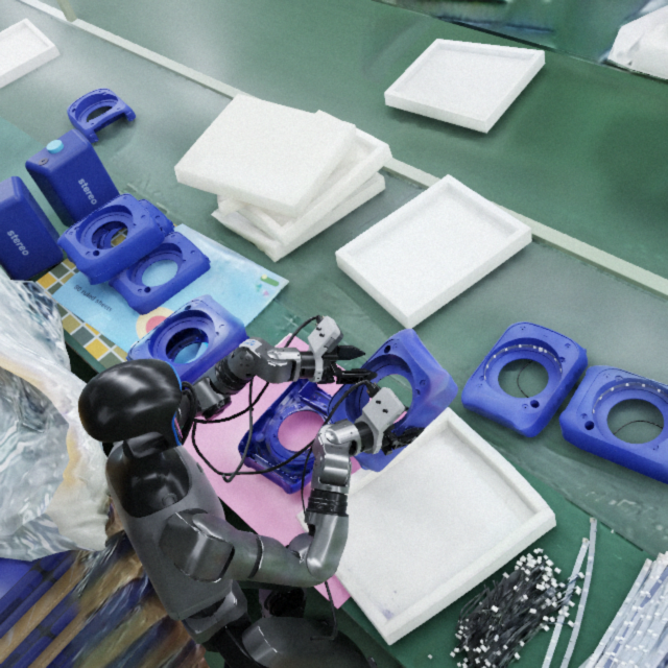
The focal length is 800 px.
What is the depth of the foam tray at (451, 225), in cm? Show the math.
Actual size: about 35.5 cm
Edge pixels: (368, 293), (493, 204)
Size in pixels = sqrt((493 - 368)^2 + (293 - 204)^2) = 153 px
Depth = focal length * actual size / size in pixels = 800 * 35.5 / 153 = 185.6 cm
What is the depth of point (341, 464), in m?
1.230
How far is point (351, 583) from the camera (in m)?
1.339
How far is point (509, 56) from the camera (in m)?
2.227
